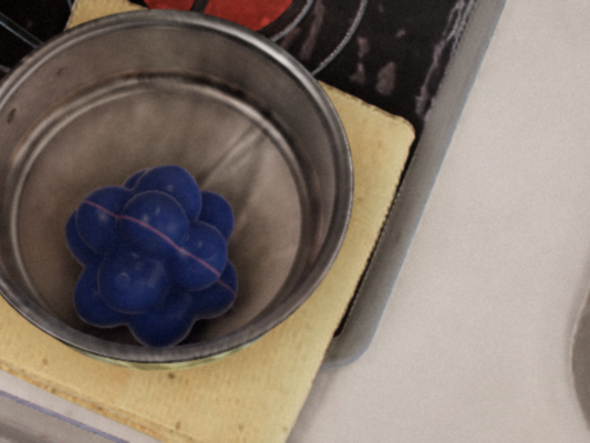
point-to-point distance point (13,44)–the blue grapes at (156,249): 9.8 centimetres.
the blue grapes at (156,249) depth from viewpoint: 38.2 centimetres.
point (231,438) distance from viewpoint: 40.3 centimetres.
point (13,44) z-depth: 44.7 centimetres.
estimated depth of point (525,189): 44.1 centimetres.
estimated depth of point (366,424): 41.2 centimetres.
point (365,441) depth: 41.0 centimetres.
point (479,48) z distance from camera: 45.4 centimetres.
